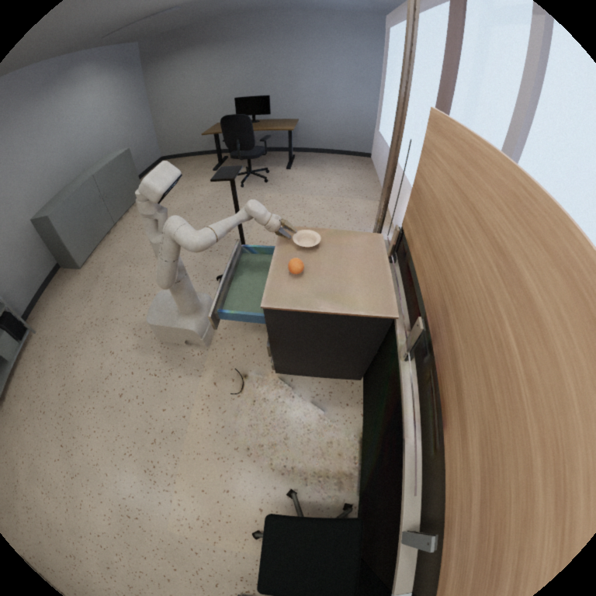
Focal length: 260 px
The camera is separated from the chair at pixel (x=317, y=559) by two feet.
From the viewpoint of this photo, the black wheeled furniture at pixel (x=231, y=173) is six feet away.
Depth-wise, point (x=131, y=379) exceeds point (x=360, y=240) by one foot.
